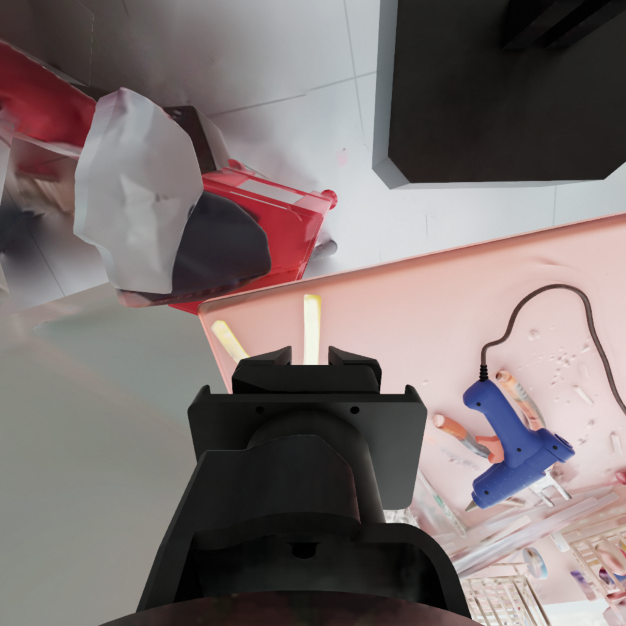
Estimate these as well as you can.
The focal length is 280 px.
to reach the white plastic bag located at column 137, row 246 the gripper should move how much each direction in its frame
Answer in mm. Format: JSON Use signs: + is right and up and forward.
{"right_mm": -234, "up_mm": 62, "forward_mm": 185}
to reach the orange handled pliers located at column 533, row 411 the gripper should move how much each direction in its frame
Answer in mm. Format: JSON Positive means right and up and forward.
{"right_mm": 224, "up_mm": -81, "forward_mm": 29}
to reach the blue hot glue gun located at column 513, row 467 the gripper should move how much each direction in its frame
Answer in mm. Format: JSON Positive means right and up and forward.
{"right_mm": 201, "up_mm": -133, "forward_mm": 8}
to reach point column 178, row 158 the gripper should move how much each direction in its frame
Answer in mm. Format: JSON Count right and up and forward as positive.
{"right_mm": -171, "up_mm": 169, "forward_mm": 206}
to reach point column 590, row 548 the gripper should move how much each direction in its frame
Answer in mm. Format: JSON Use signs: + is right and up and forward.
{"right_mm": 321, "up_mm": -256, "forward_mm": 7}
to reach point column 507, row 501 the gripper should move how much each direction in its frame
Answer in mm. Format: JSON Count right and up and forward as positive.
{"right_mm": 239, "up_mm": -225, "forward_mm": 40}
